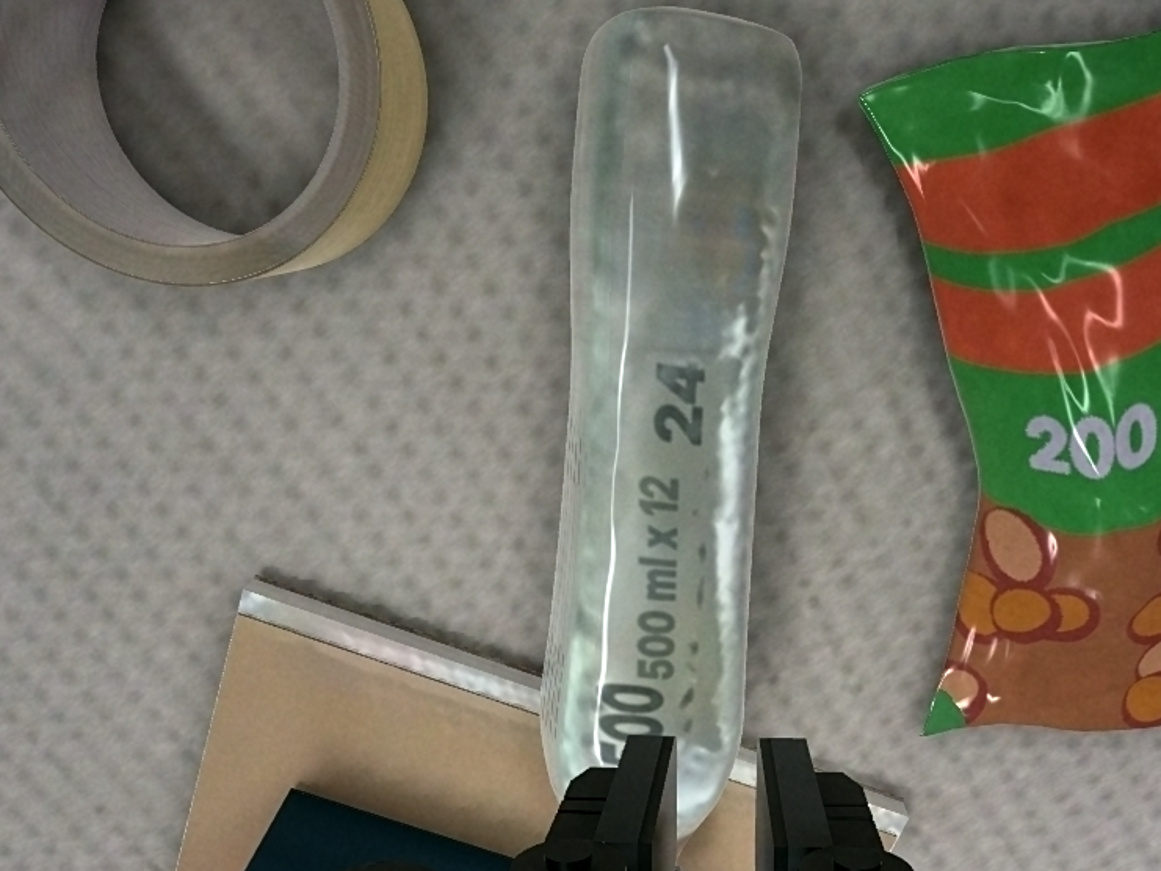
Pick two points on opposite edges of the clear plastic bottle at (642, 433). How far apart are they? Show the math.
Actual size ≈ 4.7 cm
Edge pixels: (567, 427), (757, 443)
Size in pixels = √((757 − 567)² + (443 − 427)²) = 191 px
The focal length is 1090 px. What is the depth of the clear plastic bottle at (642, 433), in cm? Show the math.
Depth = focal length × actual size / size in pixels = 1090 × 4.7 / 191 = 26.8 cm
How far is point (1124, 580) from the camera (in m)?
0.29
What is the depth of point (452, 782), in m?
0.33
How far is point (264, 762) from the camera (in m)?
0.32
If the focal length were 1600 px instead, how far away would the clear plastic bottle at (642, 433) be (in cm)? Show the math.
Depth = focal length × actual size / size in pixels = 1600 × 4.7 / 191 = 39.4 cm
